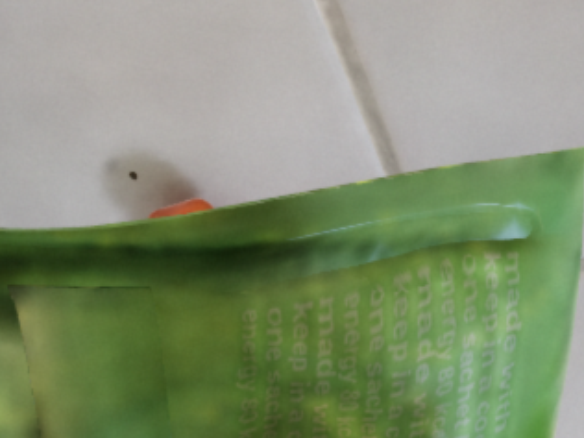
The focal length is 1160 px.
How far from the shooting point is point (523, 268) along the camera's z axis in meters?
0.119

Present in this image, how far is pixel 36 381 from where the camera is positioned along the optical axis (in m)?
0.100

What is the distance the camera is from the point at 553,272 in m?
0.121

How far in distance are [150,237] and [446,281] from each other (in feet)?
0.100

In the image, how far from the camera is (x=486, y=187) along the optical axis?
4.57 inches

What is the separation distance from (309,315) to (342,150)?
84 mm

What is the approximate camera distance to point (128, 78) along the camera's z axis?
181 mm

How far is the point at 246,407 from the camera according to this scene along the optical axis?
0.352 feet

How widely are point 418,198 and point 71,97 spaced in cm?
8.7

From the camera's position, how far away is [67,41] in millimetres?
177

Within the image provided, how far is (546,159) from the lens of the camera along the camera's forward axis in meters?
0.118

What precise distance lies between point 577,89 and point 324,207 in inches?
3.42

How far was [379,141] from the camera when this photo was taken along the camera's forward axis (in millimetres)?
187

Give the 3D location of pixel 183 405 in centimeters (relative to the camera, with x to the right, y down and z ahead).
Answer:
(-1.0, 1.7, 10.4)

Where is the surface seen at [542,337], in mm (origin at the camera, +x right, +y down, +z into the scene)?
(26, 12, 122)

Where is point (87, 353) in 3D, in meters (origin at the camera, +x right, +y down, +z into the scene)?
(-0.018, 0.012, 0.101)

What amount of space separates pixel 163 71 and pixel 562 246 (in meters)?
0.080
